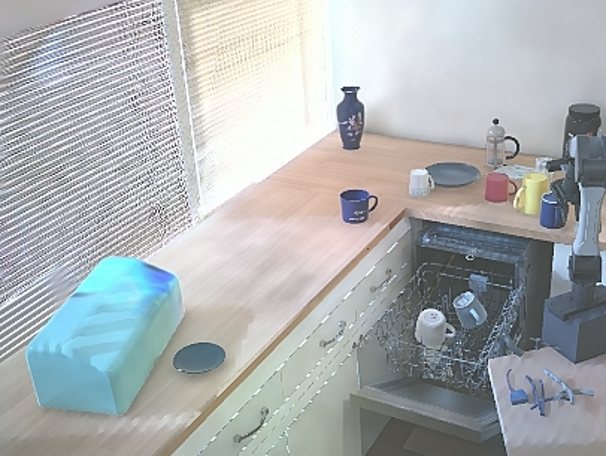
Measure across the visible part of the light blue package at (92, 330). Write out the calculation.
Real span ~ 27.5 cm
Opposite edges: (58, 310), (153, 367)
Span in the image = sqrt((153 - 58)**2 + (367 - 310)**2) = 111 px
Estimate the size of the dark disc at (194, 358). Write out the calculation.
Real span ~ 13.6 cm
Opposite edges: (173, 358), (225, 358)
Span in the image = 225 - 173 = 52 px
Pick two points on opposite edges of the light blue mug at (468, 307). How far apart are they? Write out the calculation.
Real span ~ 11.5 cm
Opposite edges: (462, 294), (477, 325)
Span in the image = sqrt((477 - 462)**2 + (325 - 294)**2) = 34 px
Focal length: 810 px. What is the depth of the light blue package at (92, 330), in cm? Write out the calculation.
Distance = focal length * real span / span in the image = 810 * 27.5 / 111 = 200.7 cm
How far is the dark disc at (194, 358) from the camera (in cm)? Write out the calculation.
Distance = focal length * real span / span in the image = 810 * 13.6 / 52 = 211.8 cm
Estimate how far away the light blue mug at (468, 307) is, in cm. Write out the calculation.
Distance = focal length * real span / span in the image = 810 * 11.5 / 34 = 274.0 cm
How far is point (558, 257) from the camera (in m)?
2.661
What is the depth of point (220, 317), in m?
2.280
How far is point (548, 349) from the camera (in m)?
2.294
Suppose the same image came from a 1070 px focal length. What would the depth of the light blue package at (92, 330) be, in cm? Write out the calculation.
Distance = focal length * real span / span in the image = 1070 * 27.5 / 111 = 265.1 cm
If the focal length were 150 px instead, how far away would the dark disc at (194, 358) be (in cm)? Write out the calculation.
Distance = focal length * real span / span in the image = 150 * 13.6 / 52 = 39.2 cm
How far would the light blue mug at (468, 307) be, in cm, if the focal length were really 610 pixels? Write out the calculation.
Distance = focal length * real span / span in the image = 610 * 11.5 / 34 = 206.3 cm
